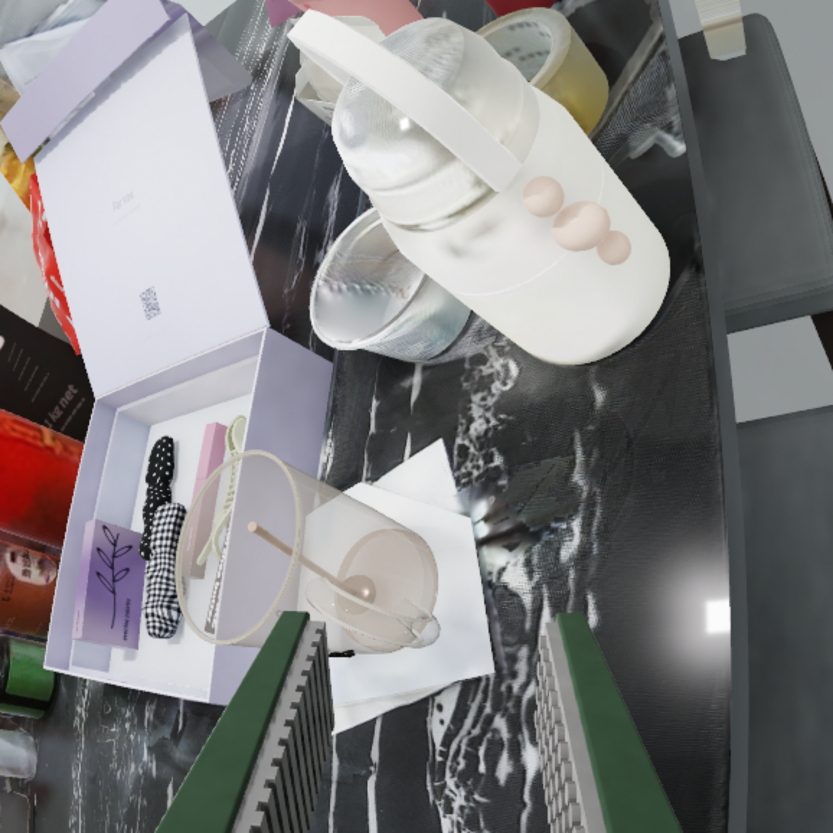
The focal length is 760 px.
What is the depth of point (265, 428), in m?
0.431
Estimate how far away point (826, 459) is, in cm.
55.7
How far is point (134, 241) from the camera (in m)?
0.491
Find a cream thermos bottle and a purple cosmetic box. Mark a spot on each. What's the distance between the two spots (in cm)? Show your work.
Cream thermos bottle: at (539, 277), depth ≈ 30.0 cm
Purple cosmetic box: at (117, 581), depth ≈ 51.5 cm
Offset in the image plane ≈ 33.5 cm
Depth offset = 51.5 − 30.0 = 21.5 cm
Total distance = √(offset in the image plane² + depth offset²) = √(33.5² + 21.5²) = 39.8 cm
